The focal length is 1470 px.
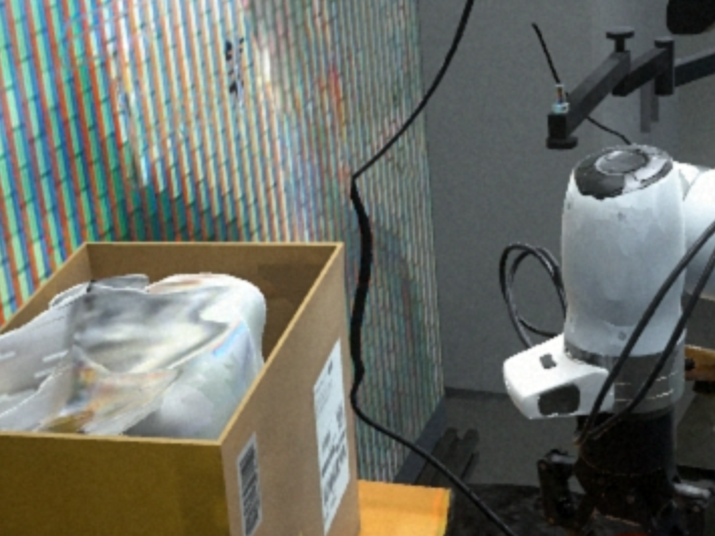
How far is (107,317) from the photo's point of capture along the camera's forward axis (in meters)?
1.168

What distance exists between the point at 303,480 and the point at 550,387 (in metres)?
0.321

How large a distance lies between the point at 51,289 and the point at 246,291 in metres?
0.189

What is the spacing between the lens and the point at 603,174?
1008mm

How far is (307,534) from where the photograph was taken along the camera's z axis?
1.300 meters

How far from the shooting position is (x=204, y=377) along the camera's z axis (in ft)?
3.951

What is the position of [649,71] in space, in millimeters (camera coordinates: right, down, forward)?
(343, -231, 1717)

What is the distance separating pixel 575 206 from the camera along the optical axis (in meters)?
1.011

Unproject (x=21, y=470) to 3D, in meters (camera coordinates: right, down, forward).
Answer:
(-0.249, 0.150, 1.097)

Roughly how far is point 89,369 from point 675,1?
576 mm

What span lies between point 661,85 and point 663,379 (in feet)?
2.583

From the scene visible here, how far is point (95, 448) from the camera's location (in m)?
1.075

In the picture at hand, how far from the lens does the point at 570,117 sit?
153.4cm

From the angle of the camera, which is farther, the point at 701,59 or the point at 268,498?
the point at 701,59

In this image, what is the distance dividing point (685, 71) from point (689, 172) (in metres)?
0.740

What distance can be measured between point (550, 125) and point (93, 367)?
0.607 metres

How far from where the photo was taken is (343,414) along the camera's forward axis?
4.657 feet

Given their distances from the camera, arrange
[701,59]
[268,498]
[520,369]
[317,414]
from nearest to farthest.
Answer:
1. [520,369]
2. [268,498]
3. [317,414]
4. [701,59]

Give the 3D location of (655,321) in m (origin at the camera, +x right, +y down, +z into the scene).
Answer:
(0.208, 0.037, 1.021)

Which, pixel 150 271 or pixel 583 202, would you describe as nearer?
pixel 583 202

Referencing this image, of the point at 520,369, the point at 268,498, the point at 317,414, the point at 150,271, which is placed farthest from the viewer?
the point at 150,271

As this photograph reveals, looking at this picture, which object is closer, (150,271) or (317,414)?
(317,414)

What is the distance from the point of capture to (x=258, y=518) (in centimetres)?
114.5
